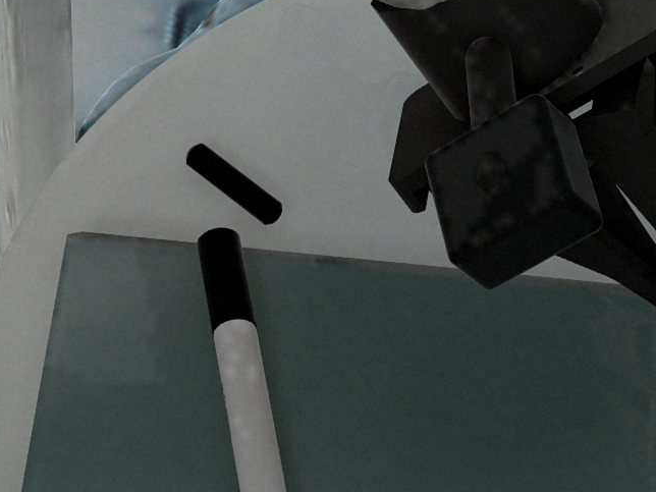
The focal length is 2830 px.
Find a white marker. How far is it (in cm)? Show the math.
Pixel: (255, 419)
Edges: (226, 411), (269, 403)
Apparent span = √((269 − 226)² + (411 − 403)²) = 44 px
Physical span ≈ 1.5 cm
Distance = focal length × physical span / apparent span = 2830 × 1.5 / 44 = 96.5 cm
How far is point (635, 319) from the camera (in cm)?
99.2
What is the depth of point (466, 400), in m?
0.968
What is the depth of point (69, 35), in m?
1.315
